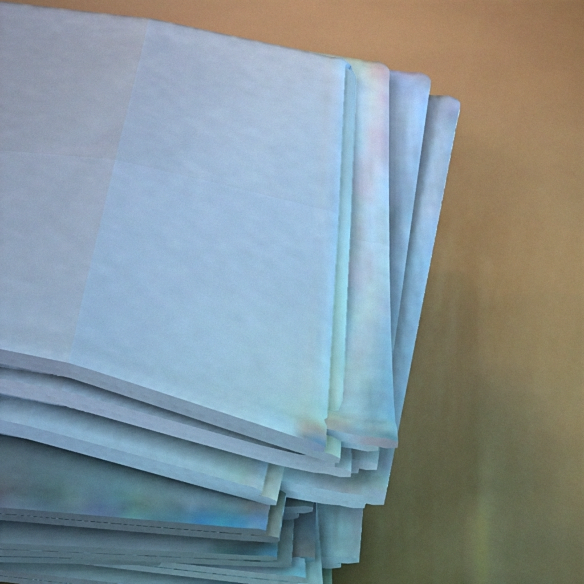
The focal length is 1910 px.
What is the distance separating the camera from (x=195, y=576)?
0.490 meters

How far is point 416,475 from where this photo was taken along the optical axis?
1.820 ft

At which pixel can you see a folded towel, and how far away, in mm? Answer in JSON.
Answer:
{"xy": [268, 191], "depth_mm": 514}

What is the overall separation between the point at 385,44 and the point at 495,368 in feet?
0.515

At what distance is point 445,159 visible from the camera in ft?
1.864

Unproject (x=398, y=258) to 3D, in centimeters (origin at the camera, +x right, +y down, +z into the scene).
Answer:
(3.0, -0.9, 53.6)

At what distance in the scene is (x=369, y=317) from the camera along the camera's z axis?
0.501m

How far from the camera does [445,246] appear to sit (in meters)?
0.619

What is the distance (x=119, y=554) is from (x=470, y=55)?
27.7 cm

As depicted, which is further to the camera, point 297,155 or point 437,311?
point 437,311

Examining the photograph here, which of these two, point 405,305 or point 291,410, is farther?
point 405,305

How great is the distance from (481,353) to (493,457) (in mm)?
41

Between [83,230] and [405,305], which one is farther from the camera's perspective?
[405,305]

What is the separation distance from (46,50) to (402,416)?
150 millimetres

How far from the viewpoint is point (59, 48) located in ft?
1.807

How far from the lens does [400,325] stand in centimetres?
52.4

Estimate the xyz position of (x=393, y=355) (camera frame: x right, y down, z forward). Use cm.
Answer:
(2.7, 1.7, 51.7)

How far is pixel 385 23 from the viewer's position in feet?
2.288
